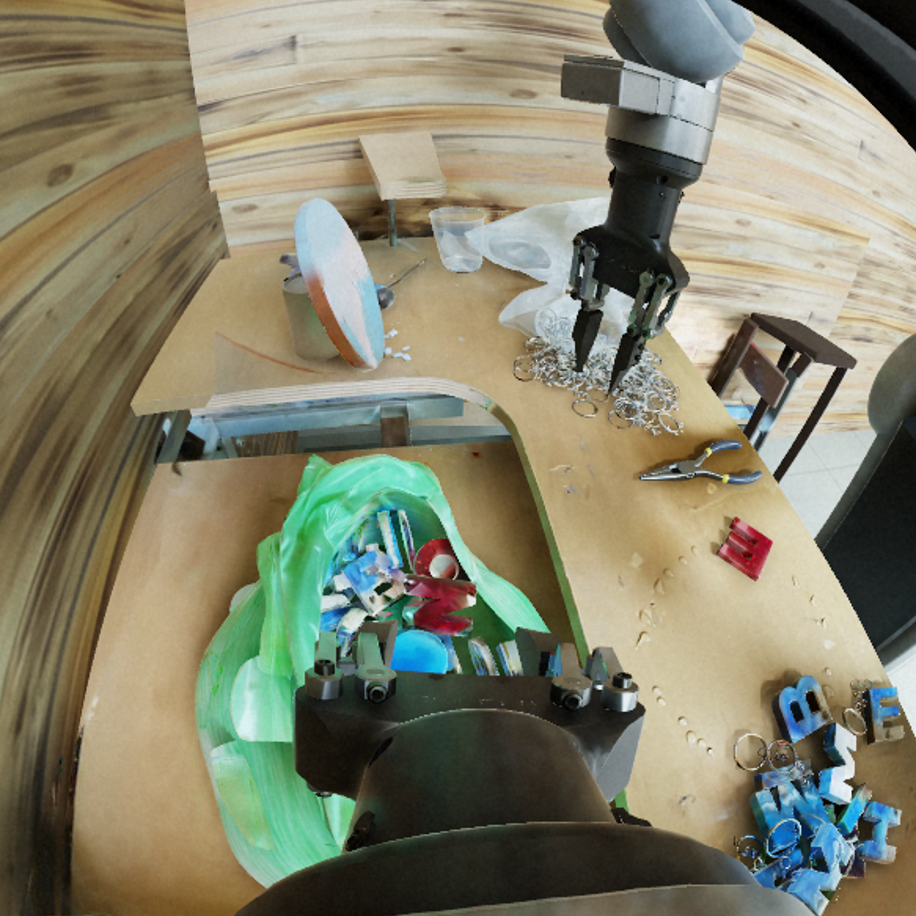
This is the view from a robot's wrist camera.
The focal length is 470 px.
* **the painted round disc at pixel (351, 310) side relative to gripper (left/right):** left
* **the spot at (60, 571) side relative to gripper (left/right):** left
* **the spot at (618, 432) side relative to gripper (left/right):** right
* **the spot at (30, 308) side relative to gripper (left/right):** left
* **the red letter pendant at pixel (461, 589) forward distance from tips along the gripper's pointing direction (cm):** 7.7
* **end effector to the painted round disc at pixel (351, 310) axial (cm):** 15.7
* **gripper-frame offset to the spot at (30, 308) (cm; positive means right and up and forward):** (-37.7, 22.7, 5.2)
